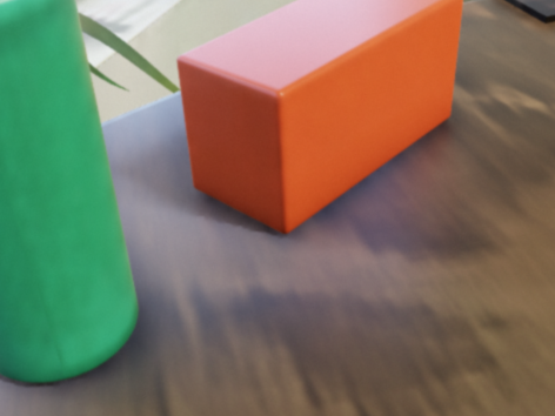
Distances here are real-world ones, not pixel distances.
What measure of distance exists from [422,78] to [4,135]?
0.099 meters

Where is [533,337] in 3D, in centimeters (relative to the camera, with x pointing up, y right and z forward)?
(-2.1, 4.1, 12.2)

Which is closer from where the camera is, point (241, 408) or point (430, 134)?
point (241, 408)

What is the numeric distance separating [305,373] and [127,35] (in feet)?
2.227

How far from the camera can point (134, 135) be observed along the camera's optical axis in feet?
0.598

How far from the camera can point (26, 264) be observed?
0.102m

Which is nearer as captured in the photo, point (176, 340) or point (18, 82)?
point (18, 82)

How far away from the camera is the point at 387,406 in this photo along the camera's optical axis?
112 mm

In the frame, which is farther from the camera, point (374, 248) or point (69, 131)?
point (374, 248)

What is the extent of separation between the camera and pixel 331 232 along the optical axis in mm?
147

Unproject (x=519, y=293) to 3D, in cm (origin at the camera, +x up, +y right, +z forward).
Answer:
(-1.5, 4.2, 13.1)

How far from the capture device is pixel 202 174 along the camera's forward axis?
0.155 m

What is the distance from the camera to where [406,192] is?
15.7 cm

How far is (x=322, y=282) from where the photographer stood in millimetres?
135

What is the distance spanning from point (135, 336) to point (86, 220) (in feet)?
0.095

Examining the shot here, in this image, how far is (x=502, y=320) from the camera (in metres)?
0.126

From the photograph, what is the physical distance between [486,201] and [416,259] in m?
0.024
